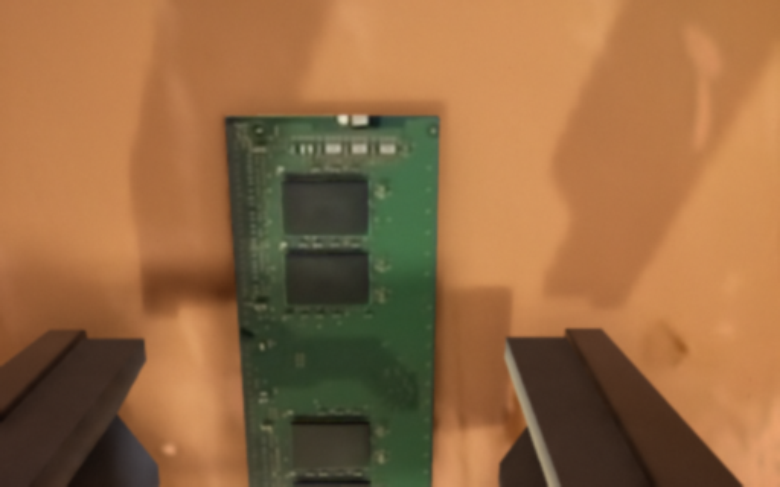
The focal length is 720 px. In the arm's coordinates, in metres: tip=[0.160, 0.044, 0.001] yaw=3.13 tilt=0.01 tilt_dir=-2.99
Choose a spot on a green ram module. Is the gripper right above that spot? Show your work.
Green ram module: at (331, 340)
Spot straight below the gripper: (333, 362)
Gap right in the picture ≈ 0.000 m
Gap up in the picture ≈ 0.004 m
Picture right, in the arm's axes = (cos(yaw), sin(yaw)) = (cos(3.13), sin(3.13)) = (-1.000, 0.012)
Picture up, in the arm's axes = (-sin(yaw), cos(yaw)) = (-0.012, -1.000)
Move = gap right × picture right + gap up × picture up = 0.000 × (-1.000, 0.012) + 0.004 × (-0.012, -1.000) = (0.000, -0.004) m
Goal = tip + move = (0.160, 0.044) + (0.000, -0.004) = (0.160, 0.040) m
Distance to move = √(0.000² + (-0.004)²) = 0.004 m
Lined up (within 0.02 m)? 0.004 < 0.02, so yes
